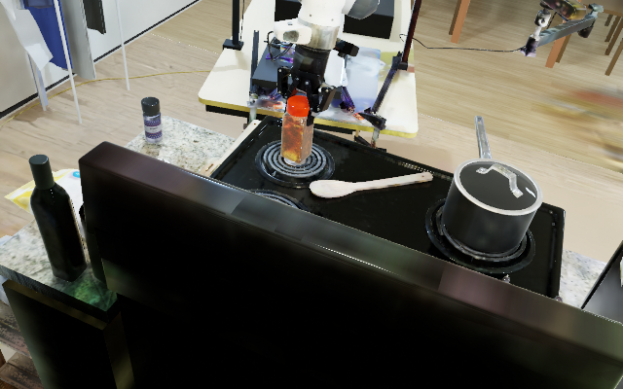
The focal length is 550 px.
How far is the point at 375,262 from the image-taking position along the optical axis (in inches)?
27.40

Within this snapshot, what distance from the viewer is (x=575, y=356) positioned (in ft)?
2.108

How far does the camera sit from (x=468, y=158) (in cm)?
298.7

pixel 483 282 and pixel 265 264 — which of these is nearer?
pixel 483 282

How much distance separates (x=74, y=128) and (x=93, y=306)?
2.066 metres

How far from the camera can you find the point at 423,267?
0.696m

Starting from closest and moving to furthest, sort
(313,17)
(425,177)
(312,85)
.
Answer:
(313,17) → (312,85) → (425,177)

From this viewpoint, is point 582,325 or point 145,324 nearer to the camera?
point 582,325

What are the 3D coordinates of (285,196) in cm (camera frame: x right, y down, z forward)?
(-5.6, 0.5, 120.3)

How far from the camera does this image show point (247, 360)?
968 mm

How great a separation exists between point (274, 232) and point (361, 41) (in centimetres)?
146.4

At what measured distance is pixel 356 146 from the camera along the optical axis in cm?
137.4

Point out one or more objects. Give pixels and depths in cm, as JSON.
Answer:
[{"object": "dark bottle", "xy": [60, 255], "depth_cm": 99.6}, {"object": "glass pot lid", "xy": [500, 183], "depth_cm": 109.9}, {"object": "spice jar", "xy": [296, 147], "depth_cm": 125.3}, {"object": "wooden spoon", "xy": [337, 192], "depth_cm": 123.2}, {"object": "stove burner coil", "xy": [476, 252], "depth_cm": 112.2}]

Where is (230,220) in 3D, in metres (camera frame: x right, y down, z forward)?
(-0.109, 0.035, 0.739)

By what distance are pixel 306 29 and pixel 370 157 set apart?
15.19 inches

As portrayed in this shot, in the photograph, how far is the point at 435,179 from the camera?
1.316 metres

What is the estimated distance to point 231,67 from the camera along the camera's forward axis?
1786 millimetres

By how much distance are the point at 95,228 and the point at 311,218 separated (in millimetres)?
365
